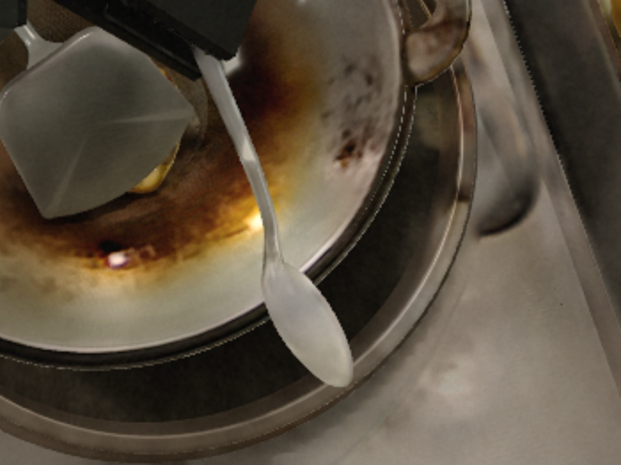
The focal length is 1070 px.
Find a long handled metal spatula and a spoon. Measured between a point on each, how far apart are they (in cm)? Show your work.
Long handled metal spatula: at (87, 103), depth ≈ 63.1 cm
Spoon: at (282, 286), depth ≈ 39.9 cm
Offset across the image ≈ 12.8 cm
Depth offset = 63.1 − 39.9 = 23.2 cm
Distance = √(offset across the image² + depth offset²) = √(12.8² + 23.2²) = 26.5 cm
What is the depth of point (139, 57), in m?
0.633
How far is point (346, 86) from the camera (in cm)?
62.2
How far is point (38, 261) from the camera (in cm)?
63.3
